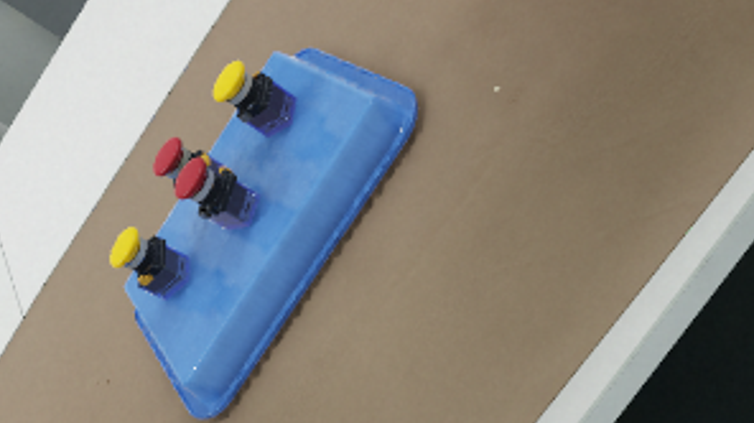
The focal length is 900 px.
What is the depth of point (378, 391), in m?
0.620
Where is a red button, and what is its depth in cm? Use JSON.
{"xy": [225, 210], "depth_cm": 75.8}
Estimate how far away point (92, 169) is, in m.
1.247
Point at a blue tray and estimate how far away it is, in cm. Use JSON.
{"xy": [248, 268], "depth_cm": 75.0}
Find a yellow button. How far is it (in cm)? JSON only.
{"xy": [273, 110], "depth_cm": 78.4}
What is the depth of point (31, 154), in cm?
151.2
